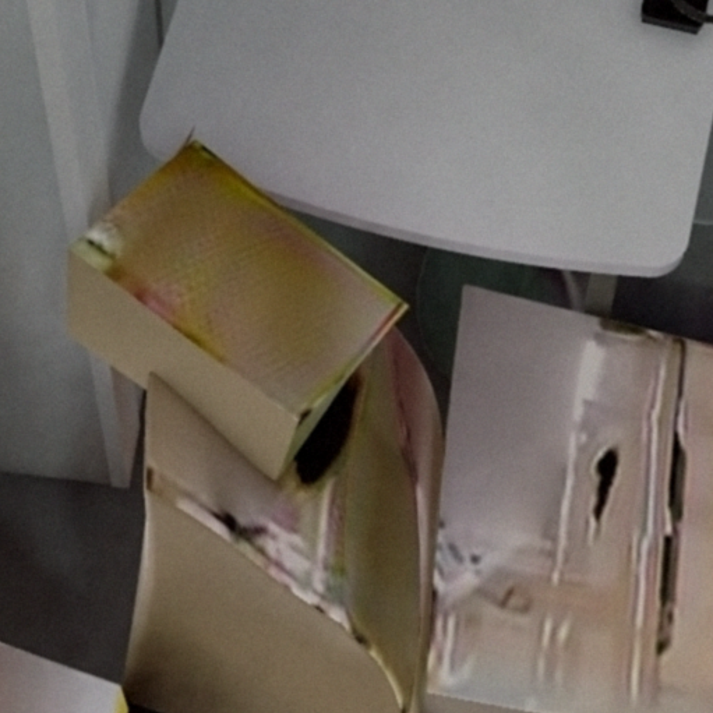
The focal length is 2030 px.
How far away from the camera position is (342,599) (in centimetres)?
201.6

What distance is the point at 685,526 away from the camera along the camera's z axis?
7.497ft

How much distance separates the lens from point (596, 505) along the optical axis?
228.6cm

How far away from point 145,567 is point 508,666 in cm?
40.6

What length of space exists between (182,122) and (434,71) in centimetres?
28.1

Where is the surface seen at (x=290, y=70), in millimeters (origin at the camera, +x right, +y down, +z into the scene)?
(-71, -311, 2195)

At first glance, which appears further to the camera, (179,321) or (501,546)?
(501,546)

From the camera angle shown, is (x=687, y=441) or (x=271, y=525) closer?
(x=271, y=525)

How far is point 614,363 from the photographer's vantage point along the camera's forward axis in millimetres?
2359

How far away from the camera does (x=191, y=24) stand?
7.265ft

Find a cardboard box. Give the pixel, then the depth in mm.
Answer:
(590,519), 2279 mm

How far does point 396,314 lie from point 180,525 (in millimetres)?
302

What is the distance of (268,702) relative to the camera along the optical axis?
2.26m

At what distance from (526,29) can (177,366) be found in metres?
0.56

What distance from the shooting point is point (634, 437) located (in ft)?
7.62

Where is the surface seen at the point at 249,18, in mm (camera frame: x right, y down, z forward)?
(-118, -372, 2220)

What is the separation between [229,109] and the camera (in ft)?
7.13
